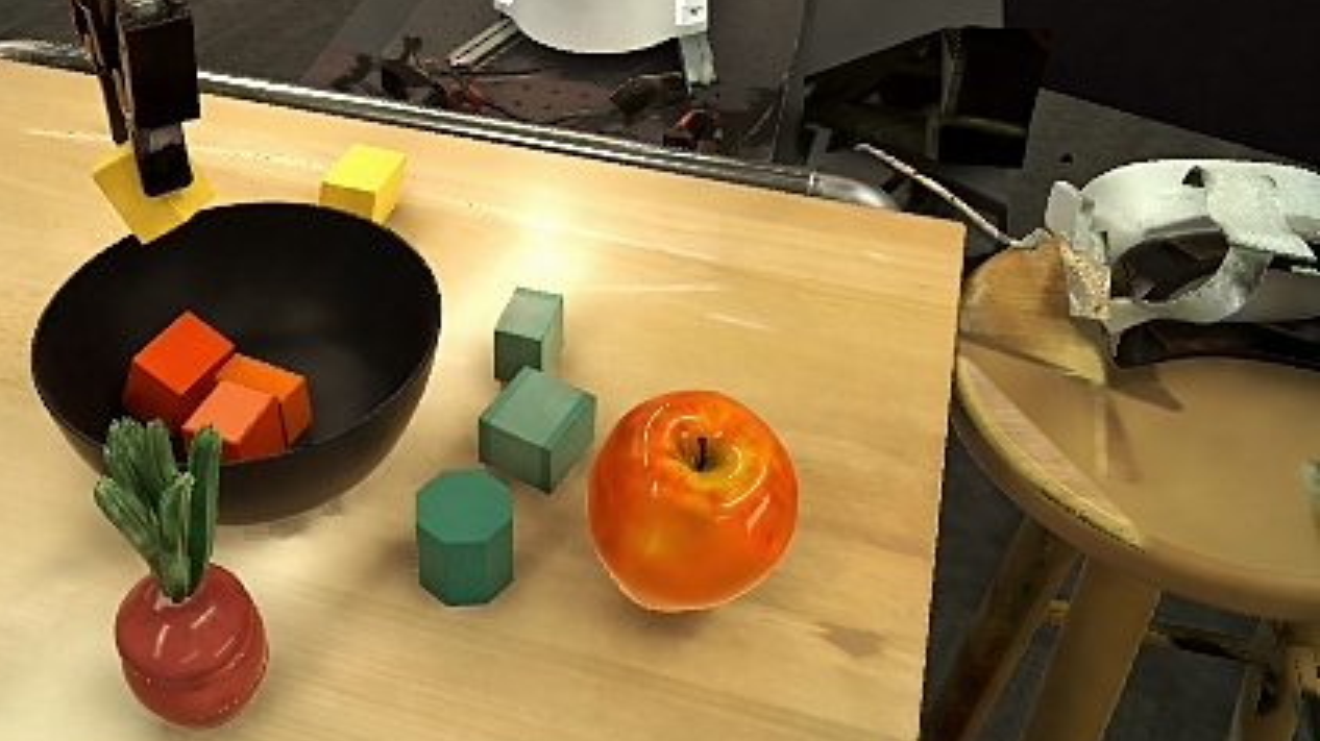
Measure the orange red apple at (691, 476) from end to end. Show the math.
True size ≈ 7.7 cm
Endpoints: (691, 390), (691, 608)
Apparent size = 608 - 390 = 218 px
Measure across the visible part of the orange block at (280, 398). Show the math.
True size ≈ 4.5 cm
Endpoints: (234, 356), (309, 424)
Apparent size = √((309 - 234)² + (424 - 356)²) = 101 px
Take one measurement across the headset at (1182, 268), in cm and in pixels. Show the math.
True size ≈ 11.3 cm
Endpoints: (1182, 159), (1182, 358)
Apparent size = 358 - 159 = 199 px
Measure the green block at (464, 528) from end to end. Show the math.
True size ≈ 5.2 cm
Endpoints: (464, 469), (464, 606)
Apparent size = 606 - 469 = 137 px
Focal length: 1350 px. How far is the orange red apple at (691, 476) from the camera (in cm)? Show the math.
Distance from the camera = focal length × true size / apparent size = 1350 × 7.7 / 218 = 47.7 cm
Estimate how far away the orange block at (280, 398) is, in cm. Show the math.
Distance from the camera = focal length × true size / apparent size = 1350 × 4.5 / 101 = 60.1 cm
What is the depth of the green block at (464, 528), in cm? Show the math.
Distance from the camera = focal length × true size / apparent size = 1350 × 5.2 / 137 = 51.2 cm
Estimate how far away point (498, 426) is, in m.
0.571
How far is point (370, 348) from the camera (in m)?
0.634
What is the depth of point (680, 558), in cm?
47.2
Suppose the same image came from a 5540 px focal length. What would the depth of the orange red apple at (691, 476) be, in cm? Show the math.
Distance from the camera = focal length × true size / apparent size = 5540 × 7.7 / 218 = 195.7 cm
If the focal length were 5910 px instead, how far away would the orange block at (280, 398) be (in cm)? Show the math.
Distance from the camera = focal length × true size / apparent size = 5910 × 4.5 / 101 = 263.3 cm
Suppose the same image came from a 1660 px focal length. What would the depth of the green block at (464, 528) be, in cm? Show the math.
Distance from the camera = focal length × true size / apparent size = 1660 × 5.2 / 137 = 63.0 cm
